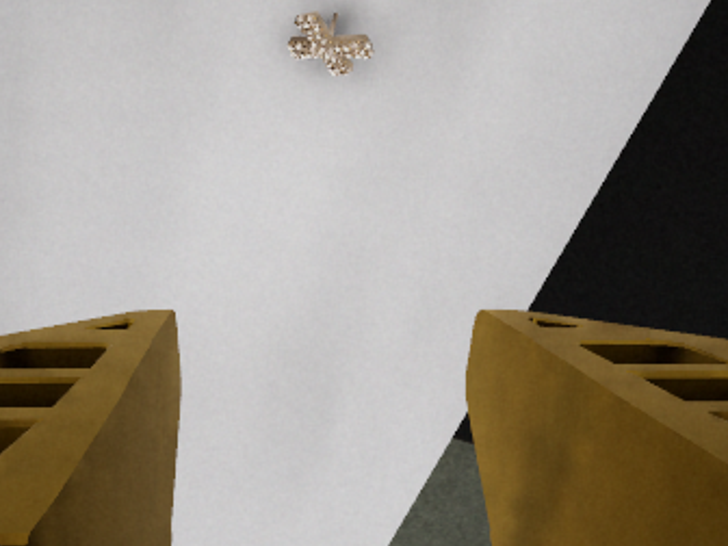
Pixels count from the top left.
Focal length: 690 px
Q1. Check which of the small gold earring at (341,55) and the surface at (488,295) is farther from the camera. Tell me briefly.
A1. The surface at (488,295).

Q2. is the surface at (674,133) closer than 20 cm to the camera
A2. No

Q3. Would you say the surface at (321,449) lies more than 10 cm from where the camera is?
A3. Yes

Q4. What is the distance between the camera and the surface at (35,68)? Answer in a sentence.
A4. I'd say 13.7 cm.

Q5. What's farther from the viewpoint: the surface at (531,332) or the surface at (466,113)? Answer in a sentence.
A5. The surface at (466,113) is more distant.

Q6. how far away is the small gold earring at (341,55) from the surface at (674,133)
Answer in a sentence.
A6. I get 25.7 cm.

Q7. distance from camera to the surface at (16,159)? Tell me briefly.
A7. About 14.4 cm from the camera.

